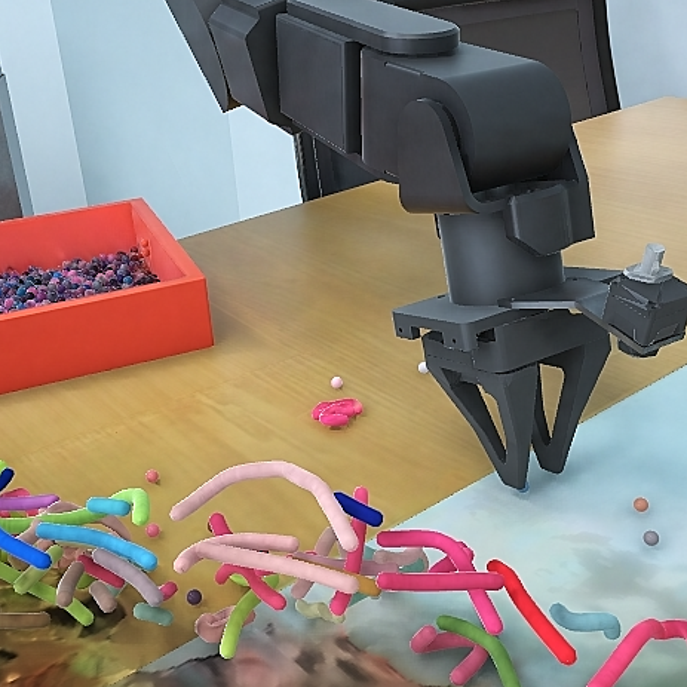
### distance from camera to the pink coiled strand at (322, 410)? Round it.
Somewhere near 58 centimeters.

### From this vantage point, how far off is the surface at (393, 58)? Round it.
Close to 46 centimeters.

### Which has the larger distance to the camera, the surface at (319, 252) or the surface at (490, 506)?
It's the surface at (319, 252).

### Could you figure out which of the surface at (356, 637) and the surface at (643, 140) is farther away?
I think the surface at (643, 140).

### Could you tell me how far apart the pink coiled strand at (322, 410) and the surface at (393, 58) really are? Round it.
Around 22 centimeters, point to point.

